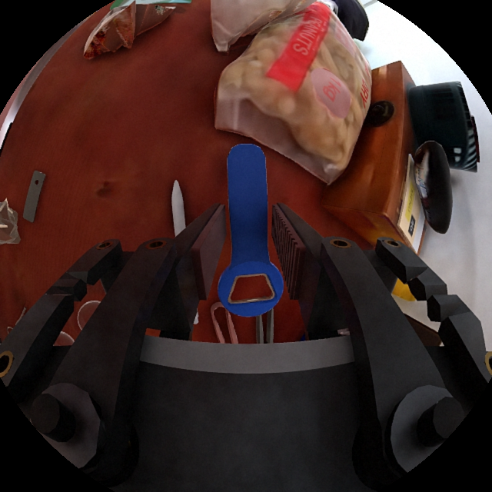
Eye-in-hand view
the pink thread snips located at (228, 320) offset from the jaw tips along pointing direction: 1 inch
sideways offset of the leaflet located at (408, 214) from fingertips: right: 7 inches
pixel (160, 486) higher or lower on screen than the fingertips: lower
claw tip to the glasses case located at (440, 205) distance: 9 inches
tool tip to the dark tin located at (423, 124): 10 inches
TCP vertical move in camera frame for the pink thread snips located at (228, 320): down
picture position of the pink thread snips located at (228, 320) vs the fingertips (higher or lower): lower
